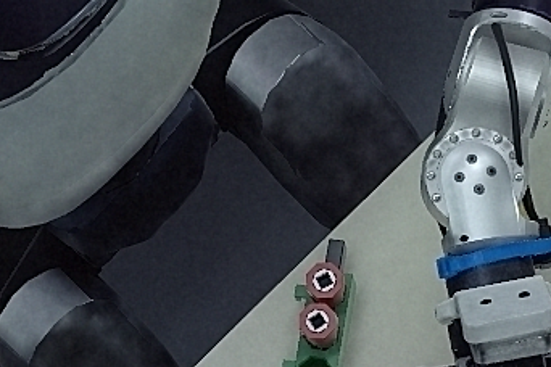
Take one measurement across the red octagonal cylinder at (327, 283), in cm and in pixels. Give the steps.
Actual size ≈ 2.3 cm
Edge pixels: (314, 297), (341, 270)
Size in the image = √((341 − 314)² + (297 − 270)²) = 38 px
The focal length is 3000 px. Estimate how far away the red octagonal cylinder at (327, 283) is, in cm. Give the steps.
Depth = focal length × actual size / size in the image = 3000 × 2.3 / 38 = 181.6 cm
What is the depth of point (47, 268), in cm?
200.5
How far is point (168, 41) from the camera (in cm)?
164.2
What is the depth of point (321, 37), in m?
1.996
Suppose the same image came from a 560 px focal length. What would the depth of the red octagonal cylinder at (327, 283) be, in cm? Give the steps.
Depth = focal length × actual size / size in the image = 560 × 2.3 / 38 = 33.9 cm
